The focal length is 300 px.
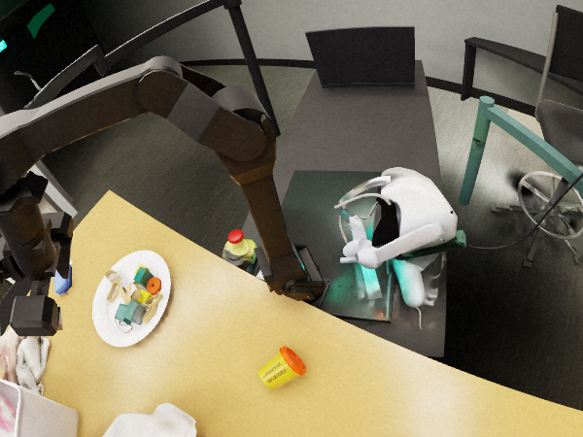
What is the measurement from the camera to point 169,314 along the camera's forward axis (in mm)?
530

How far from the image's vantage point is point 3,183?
0.596 feet

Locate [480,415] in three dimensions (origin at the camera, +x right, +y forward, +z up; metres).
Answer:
(0.260, 0.295, -0.276)

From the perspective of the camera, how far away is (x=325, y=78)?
1051 millimetres

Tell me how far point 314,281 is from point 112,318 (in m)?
0.457

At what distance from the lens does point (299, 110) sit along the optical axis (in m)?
1.030

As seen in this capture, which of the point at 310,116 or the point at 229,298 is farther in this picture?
the point at 310,116

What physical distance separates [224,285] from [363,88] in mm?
885

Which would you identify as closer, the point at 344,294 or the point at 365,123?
the point at 344,294

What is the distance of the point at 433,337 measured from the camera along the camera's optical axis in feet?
1.512

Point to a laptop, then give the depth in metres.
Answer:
(354,61), 0.947 metres

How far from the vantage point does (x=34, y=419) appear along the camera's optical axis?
1.013 feet

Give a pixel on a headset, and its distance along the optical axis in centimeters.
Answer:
[421,207], 41.8 centimeters

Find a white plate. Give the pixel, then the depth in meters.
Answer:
(158, 268), 0.590 meters

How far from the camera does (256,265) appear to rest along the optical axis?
656mm

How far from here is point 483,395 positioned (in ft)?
1.020

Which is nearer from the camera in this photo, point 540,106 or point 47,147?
point 47,147

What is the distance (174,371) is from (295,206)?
452 mm

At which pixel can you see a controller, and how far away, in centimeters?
(410,296), 48.8 centimeters

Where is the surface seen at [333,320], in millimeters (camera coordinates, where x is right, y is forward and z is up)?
(66, 451, -162)

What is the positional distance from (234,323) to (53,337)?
1.752 feet
